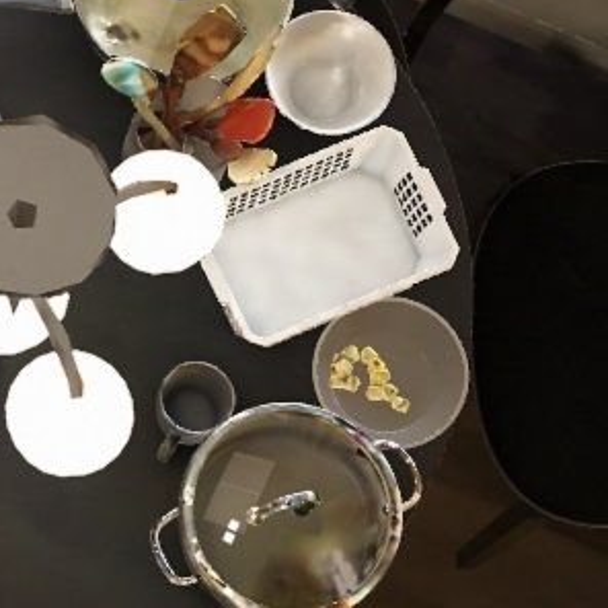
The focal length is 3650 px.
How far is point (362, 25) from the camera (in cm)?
443.3
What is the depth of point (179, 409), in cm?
438.1
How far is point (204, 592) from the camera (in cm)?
432.9
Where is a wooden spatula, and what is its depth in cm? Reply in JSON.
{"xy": [243, 81], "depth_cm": 429.8}
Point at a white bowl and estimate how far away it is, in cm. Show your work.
Position in the image: (348, 81)
Endpoints: (308, 131), (356, 16)
Size in pixels = sqrt((356 - 308)^2 + (131 - 16)^2) = 125 px
Actual size ≈ 15.1 cm
Distance = focal length * actual size / size in pixels = 3650 * 15.1 / 125 = 440.9 cm
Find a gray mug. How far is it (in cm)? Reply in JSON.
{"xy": [198, 413], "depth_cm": 438.1}
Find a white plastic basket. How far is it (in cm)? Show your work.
Position in the image: (257, 270)
Endpoints: (209, 284), (437, 189)
Size in pixels = sqrt((437 - 209)^2 + (284 - 189)^2) = 247 px
Actual size ≈ 29.9 cm
Distance = focal length * actual size / size in pixels = 3650 * 29.9 / 247 = 441.8 cm
